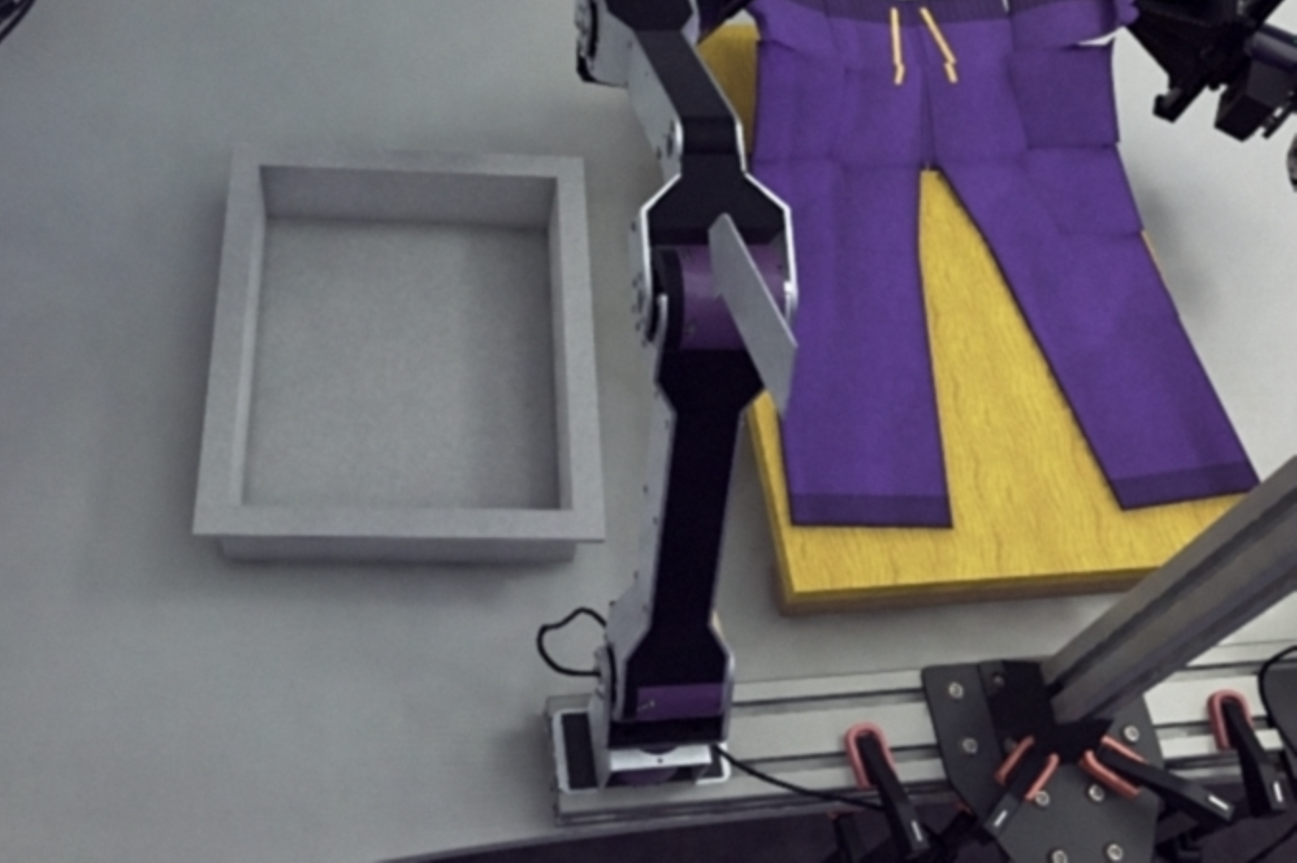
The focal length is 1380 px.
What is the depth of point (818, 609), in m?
1.03
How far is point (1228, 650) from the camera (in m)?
1.02
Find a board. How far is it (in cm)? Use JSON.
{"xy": [989, 401], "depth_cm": 103.3}
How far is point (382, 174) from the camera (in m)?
1.12
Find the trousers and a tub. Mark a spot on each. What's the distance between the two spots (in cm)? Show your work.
Trousers: pixel (916, 106), depth ≈ 113.8 cm
Tub: pixel (419, 322), depth ≈ 113.0 cm
Gap in the image plane ≈ 44.5 cm
Depth gap = 113.8 - 113.0 = 0.8 cm
Distance = sqrt(gap in the image plane^2 + depth gap^2) = sqrt(44.5^2 + 0.8^2) = 44.5 cm
